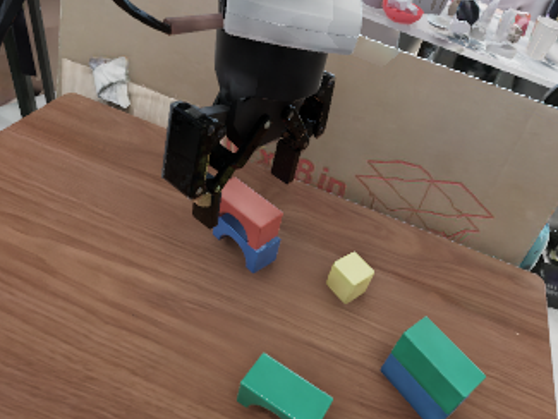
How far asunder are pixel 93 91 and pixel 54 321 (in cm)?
33.0

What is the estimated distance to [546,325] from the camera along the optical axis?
439mm

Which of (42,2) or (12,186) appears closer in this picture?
(12,186)

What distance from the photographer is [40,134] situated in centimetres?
51.4

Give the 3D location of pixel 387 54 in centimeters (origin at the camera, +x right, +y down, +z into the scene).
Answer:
(11.0, -15.8, 46.5)

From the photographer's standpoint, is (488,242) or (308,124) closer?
(308,124)

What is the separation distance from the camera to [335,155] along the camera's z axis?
0.53 metres

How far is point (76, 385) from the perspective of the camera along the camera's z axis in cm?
33.0

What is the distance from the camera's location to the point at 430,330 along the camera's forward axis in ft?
1.11

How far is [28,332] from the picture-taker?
353 mm

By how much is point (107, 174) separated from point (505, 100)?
1.334 ft

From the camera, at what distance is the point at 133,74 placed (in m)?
0.57

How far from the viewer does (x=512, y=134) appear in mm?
455

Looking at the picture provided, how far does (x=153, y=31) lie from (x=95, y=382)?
1.247 ft

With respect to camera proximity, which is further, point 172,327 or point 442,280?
point 442,280

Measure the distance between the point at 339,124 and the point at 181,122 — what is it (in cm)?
25.8

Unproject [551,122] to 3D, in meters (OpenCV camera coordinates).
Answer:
(0.270, -0.086, 0.438)
